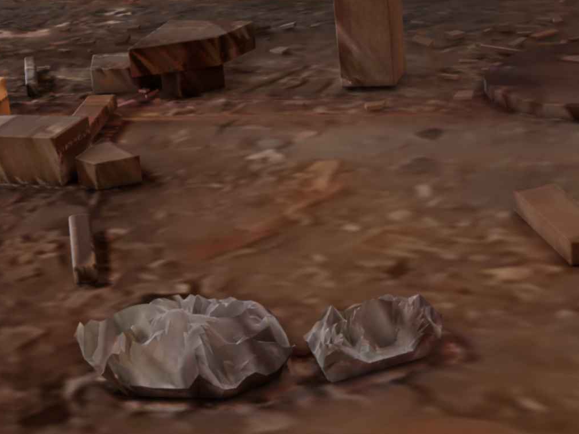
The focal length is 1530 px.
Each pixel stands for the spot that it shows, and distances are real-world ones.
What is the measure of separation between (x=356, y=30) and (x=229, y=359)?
0.886ft

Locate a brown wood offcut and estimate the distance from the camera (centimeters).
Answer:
(561, 217), 45.4 centimeters

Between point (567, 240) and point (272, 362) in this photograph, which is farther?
point (567, 240)

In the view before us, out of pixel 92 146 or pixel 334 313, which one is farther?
pixel 92 146

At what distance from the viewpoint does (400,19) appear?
63.6cm

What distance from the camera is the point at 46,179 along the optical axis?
0.543 metres

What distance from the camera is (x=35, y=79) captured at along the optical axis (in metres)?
0.664

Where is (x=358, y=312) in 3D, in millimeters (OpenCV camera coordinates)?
(17, 24, 386)

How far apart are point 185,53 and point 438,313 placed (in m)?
0.264

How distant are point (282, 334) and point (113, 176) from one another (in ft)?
0.535

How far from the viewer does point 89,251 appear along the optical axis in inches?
18.18

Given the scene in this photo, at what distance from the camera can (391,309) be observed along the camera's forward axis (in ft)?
1.282

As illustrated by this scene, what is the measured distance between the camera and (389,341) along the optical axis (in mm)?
389

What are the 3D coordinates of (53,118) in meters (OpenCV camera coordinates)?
(-0.086, -0.036, 0.558)

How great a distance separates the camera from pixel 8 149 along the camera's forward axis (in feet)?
1.784

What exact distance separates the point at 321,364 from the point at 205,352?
0.094 ft

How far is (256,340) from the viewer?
382 mm

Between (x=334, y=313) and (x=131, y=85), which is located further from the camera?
(x=131, y=85)

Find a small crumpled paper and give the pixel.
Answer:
(364,335)
